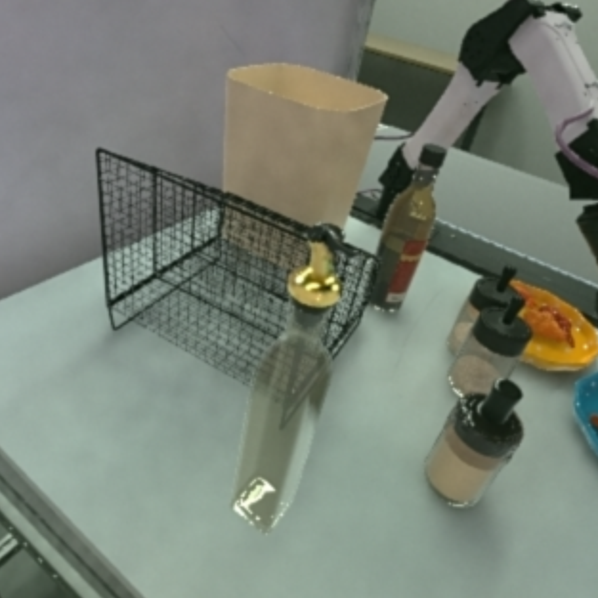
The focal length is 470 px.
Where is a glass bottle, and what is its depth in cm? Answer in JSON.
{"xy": [270, 432], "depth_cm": 34.4}
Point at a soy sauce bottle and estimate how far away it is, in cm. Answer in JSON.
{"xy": [407, 209], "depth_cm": 61.7}
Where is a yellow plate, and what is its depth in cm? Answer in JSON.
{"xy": [585, 344], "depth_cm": 70.6}
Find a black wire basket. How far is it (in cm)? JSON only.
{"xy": [102, 220], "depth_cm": 49.4}
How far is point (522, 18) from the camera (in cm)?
59.9
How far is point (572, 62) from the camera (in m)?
0.569
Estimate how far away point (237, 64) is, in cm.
85.8
